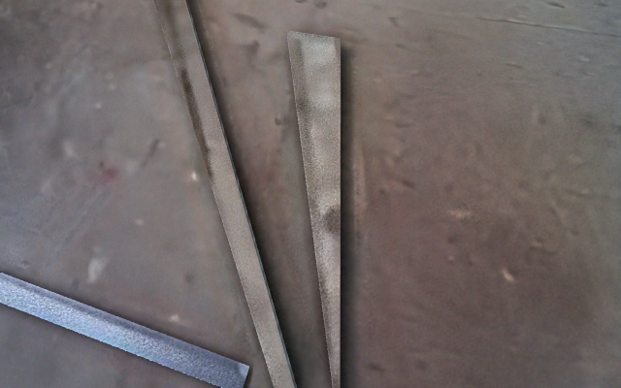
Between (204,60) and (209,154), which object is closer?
(209,154)

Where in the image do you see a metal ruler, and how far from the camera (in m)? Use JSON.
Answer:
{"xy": [199, 362], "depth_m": 0.500}

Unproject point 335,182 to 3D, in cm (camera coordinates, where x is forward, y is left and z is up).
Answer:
(53.8, -2.8, 1.3)

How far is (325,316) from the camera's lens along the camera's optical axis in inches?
19.42

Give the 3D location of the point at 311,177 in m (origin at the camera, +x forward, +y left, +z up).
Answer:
(0.541, -0.002, 0.020)

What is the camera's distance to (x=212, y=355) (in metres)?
0.50

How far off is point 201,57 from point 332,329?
0.36m

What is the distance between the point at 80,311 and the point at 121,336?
0.06 metres

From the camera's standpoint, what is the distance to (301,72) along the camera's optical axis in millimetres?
582

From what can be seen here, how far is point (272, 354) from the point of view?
1.573 feet

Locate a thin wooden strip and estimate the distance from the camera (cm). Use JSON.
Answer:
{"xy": [324, 159], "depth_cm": 54.7}

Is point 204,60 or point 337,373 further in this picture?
point 204,60

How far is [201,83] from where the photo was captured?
57.6cm

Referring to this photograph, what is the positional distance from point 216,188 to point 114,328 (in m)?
0.19

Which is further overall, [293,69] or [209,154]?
[293,69]

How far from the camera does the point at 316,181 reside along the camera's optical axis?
21.21 inches

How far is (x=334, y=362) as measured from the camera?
1.573 feet

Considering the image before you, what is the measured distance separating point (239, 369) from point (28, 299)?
253mm

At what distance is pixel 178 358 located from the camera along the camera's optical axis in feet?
1.65
